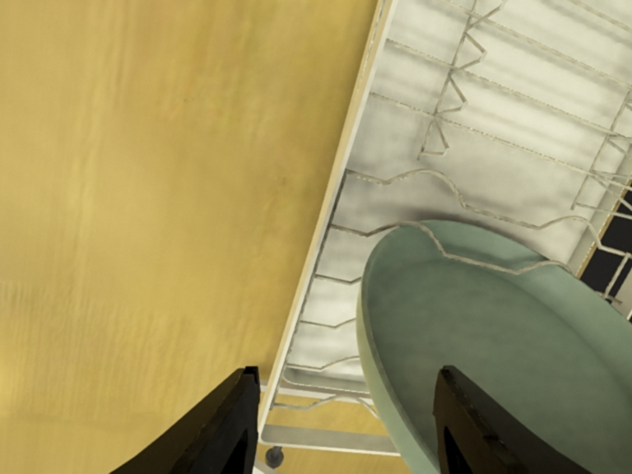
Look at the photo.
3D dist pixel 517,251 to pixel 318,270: 5.8 in.
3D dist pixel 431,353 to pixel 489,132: 6.5 in.
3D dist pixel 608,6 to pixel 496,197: 5.7 in.
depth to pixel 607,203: 11.2 in.
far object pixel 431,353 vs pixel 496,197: Pixel 496,197.
